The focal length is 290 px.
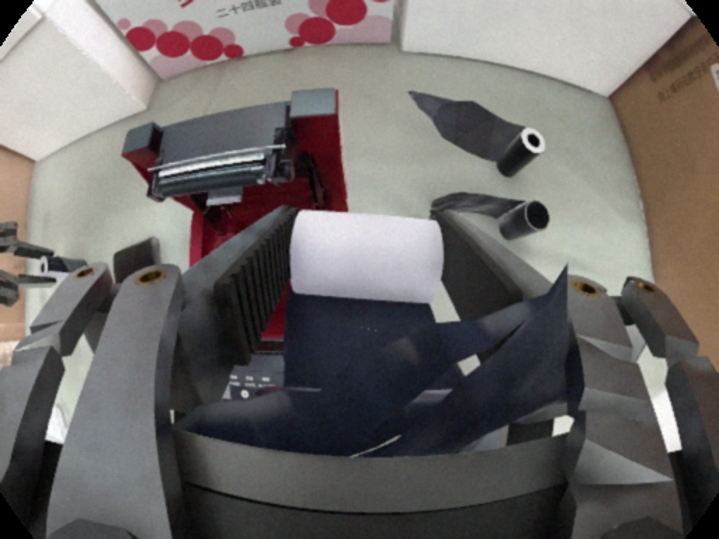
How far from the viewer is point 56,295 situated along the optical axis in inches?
1.18

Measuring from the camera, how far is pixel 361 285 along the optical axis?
9.8 centimetres

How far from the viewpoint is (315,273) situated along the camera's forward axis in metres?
0.096

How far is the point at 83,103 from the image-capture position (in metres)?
0.223

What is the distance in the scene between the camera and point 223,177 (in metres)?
0.110

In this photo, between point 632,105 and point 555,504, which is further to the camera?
point 632,105

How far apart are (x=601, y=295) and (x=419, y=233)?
6.6cm

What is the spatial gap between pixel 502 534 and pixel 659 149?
481 millimetres

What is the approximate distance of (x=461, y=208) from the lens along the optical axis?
249mm

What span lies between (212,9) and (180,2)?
4.2cm

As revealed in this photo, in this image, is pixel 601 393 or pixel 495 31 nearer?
pixel 601 393

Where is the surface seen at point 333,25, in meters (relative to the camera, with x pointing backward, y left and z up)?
(-0.264, 0.031, 0.294)

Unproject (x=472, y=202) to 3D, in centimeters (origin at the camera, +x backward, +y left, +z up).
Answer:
(-23.7, -9.9, 5.8)

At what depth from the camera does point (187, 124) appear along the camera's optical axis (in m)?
0.118

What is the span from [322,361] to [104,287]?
65 mm

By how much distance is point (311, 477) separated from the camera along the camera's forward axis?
0.018 m

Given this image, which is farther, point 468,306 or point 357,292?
point 357,292
